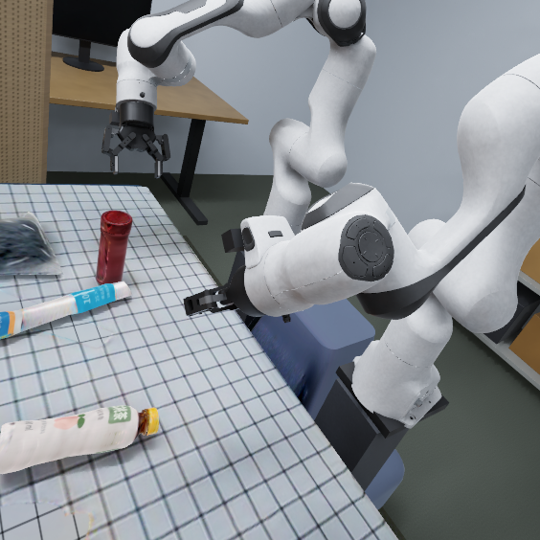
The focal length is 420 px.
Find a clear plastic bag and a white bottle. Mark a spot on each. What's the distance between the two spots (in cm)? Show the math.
Clear plastic bag: pixel (25, 237), depth ≈ 96.2 cm
White bottle: pixel (41, 439), depth ≈ 58.7 cm
Gap across the image ≈ 37.8 cm
Depth gap = 96.2 − 58.7 = 37.5 cm
Total distance = √(gap across the image² + depth gap²) = √(37.8² + 37.5²) = 53.2 cm
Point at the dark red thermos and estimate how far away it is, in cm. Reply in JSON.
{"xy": [114, 262], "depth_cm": 92.5}
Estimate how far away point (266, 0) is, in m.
0.90
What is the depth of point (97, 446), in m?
0.62
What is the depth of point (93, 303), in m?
0.87
